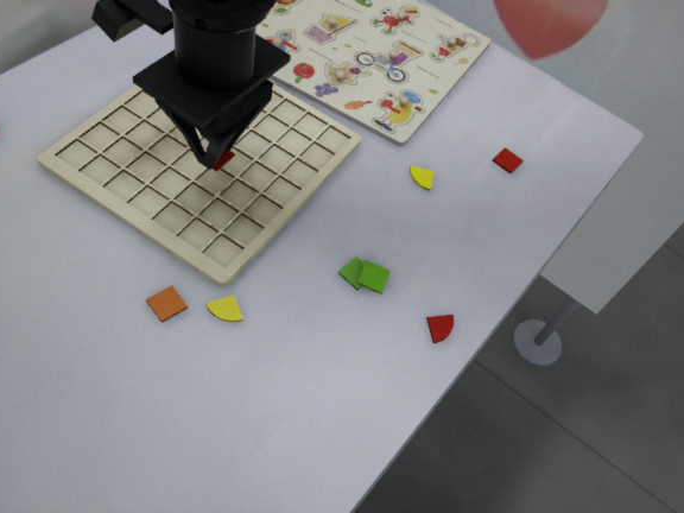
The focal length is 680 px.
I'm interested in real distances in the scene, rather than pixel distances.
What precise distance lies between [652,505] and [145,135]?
3.877ft

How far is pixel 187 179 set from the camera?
0.642 m

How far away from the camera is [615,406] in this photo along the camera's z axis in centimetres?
141.0

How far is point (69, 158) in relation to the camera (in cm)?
63.6

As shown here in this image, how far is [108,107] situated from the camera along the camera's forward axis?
67.2cm

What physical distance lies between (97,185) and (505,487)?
98.5cm

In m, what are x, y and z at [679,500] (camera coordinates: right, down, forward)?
(0.664, 0.480, 1.318)

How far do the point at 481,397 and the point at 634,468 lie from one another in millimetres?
332

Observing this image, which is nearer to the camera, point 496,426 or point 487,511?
point 487,511

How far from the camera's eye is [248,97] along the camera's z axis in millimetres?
530

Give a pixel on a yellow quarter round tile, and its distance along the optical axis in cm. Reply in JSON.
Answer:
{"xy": [233, 314], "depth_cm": 57.7}

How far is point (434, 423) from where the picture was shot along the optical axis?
133.6 centimetres

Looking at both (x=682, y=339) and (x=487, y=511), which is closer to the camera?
(x=487, y=511)

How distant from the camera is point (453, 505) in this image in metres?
1.255

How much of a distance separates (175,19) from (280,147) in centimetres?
22.0

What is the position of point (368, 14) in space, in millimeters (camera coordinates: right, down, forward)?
(32, -286, 810)

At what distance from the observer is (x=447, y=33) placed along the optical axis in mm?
812

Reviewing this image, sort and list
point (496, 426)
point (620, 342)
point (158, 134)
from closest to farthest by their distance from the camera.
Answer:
point (158, 134) < point (496, 426) < point (620, 342)
